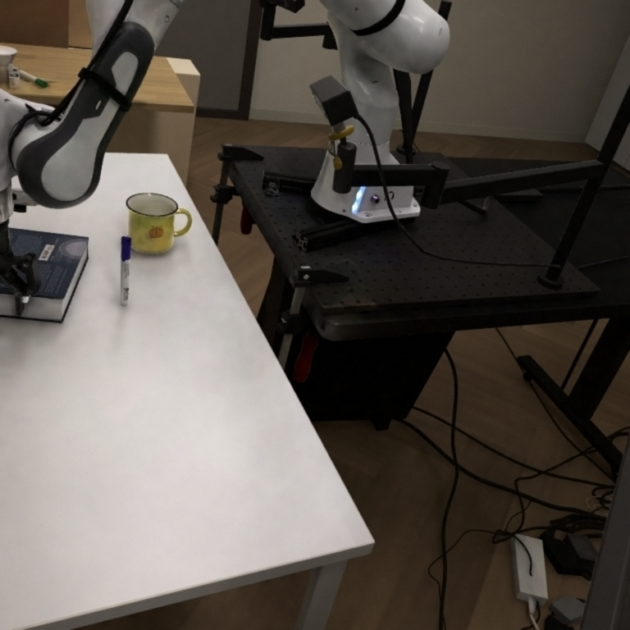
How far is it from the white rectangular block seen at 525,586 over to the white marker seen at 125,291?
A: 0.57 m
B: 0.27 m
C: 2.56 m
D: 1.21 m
D
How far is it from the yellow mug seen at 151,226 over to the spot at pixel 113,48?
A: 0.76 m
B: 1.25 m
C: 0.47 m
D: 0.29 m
C
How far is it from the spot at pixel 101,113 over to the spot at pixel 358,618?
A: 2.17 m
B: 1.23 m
B
